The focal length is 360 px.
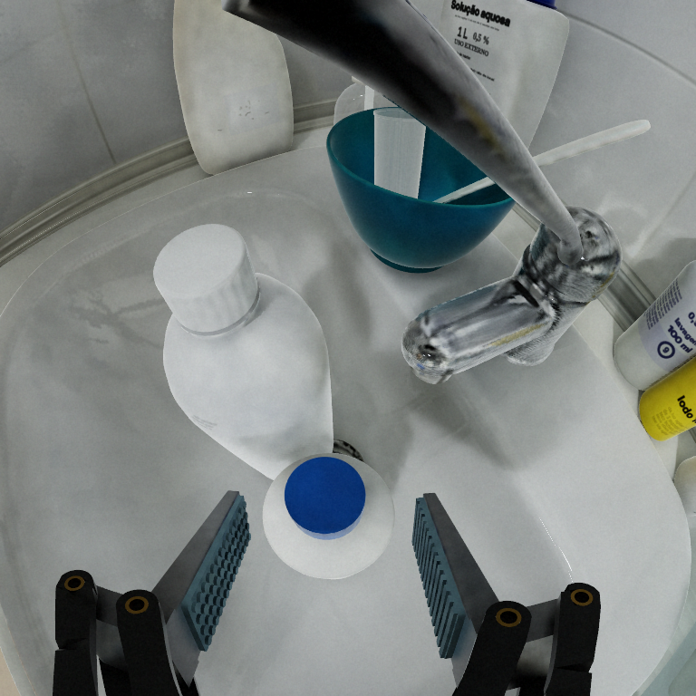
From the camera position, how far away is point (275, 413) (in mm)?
142

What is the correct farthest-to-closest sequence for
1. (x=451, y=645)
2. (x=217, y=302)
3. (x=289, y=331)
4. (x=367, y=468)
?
1. (x=367, y=468)
2. (x=289, y=331)
3. (x=217, y=302)
4. (x=451, y=645)

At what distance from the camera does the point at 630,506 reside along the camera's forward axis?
16.2cm

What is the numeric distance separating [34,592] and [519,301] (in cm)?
34.0

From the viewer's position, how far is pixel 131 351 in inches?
12.20

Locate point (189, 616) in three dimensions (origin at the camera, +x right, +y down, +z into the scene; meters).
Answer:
(-0.040, 0.068, 0.067)

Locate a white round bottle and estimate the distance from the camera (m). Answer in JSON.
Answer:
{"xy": [279, 372], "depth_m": 0.134}

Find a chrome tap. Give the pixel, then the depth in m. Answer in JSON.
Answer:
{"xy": [588, 261], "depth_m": 0.132}

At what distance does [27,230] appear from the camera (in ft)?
0.935

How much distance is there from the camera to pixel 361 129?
21.7 cm

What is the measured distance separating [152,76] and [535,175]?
400mm

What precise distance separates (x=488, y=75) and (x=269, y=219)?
0.749ft

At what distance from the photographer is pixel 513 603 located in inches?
2.41

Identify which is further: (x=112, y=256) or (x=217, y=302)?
(x=112, y=256)

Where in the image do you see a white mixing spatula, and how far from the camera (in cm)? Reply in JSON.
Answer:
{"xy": [587, 141], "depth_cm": 11.7}

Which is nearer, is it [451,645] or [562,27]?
[451,645]

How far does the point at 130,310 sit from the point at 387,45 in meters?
0.361

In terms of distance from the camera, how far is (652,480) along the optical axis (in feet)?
0.554

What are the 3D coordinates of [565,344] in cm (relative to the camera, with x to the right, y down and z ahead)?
(15.3, -0.2, 21.9)

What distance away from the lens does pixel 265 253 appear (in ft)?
1.106
